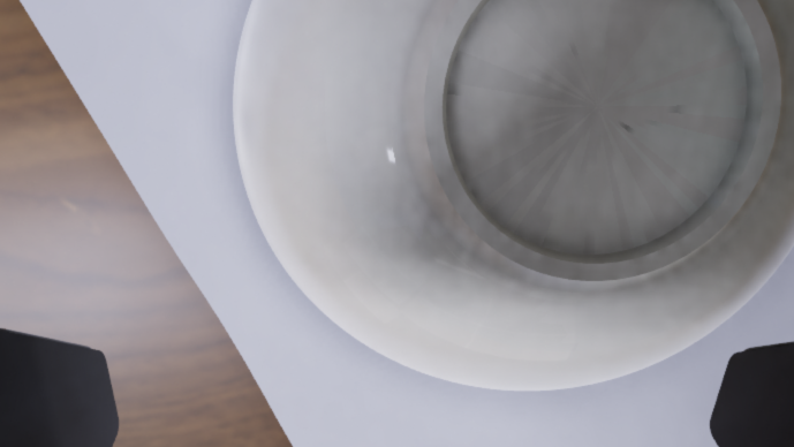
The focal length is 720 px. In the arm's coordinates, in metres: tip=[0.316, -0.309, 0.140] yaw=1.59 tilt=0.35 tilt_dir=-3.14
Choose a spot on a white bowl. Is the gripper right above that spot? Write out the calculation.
White bowl: at (520, 128)
Where the gripper would land: (392, 284)
Gap right in the image ≈ 0.021 m
Gap up in the image ≈ 0.030 m
Image right, in the arm's axes = (cos(yaw), sin(yaw)) = (cos(1.59), sin(1.59)) = (-0.019, 1.000)
Image up, in the arm's axes = (-sin(yaw), cos(yaw)) = (-1.000, -0.019)
Move = gap right × image right + gap up × image up = 0.021 × (-0.019, 1.000) + 0.030 × (-1.000, -0.019) = (-0.030, 0.020) m
Target = tip + move = (0.316, -0.309) + (-0.030, 0.020) = (0.286, -0.289) m
Length of the move = √((-0.030)² + 0.020²) = 0.036 m
Lined up (within 0.02 m)? 0.036 ≥ 0.02, so no
